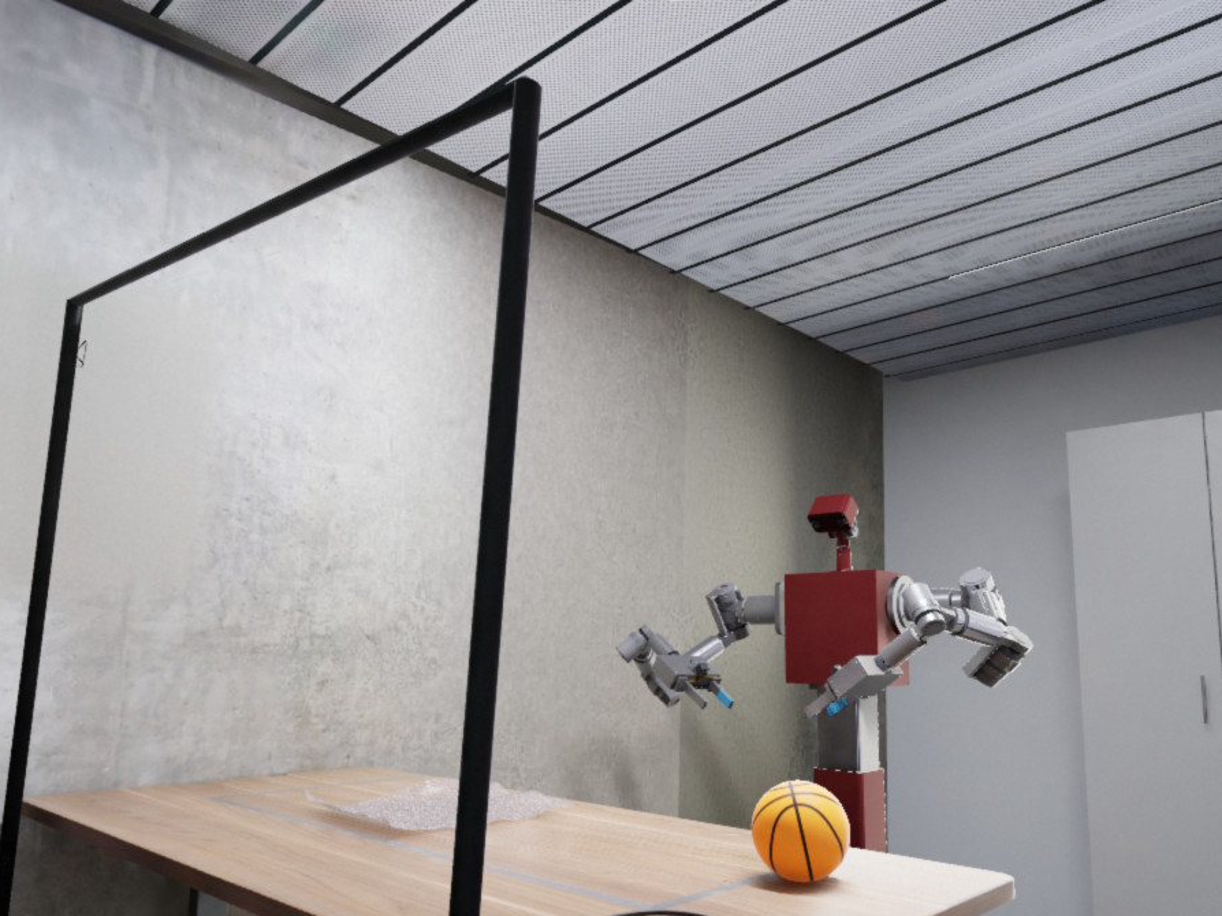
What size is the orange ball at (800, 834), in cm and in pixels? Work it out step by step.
True size: about 11.8 cm
Opposite edges: (800, 780), (800, 881)
Apparent size = 881 - 780 = 101 px
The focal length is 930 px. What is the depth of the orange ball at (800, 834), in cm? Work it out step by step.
Distance from the camera = focal length * true size / apparent size = 930 * 11.8 / 101 = 108.7 cm
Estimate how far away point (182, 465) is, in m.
1.95
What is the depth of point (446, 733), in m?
2.38
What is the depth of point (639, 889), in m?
1.10
